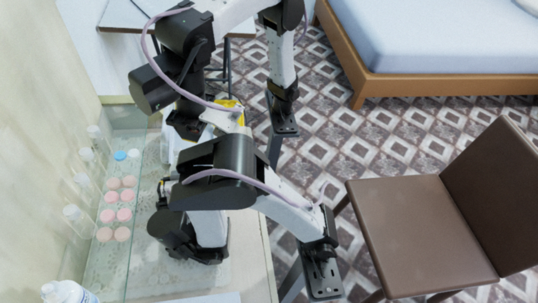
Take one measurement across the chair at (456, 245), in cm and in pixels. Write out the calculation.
Real size ≈ 43.4 cm
Edge pixels: (426, 173), (474, 287)
Size in pixels = √((474 - 426)² + (287 - 173)²) = 124 px
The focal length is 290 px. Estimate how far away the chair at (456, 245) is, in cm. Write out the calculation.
Distance = focal length × real size / size in pixels = 290 × 43.4 / 124 = 101.5 cm
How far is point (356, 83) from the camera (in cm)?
195.5
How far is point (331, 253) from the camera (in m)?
0.559
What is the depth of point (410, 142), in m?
1.925
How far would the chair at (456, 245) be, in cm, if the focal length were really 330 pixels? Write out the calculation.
Distance = focal length × real size / size in pixels = 330 × 43.4 / 124 = 115.5 cm
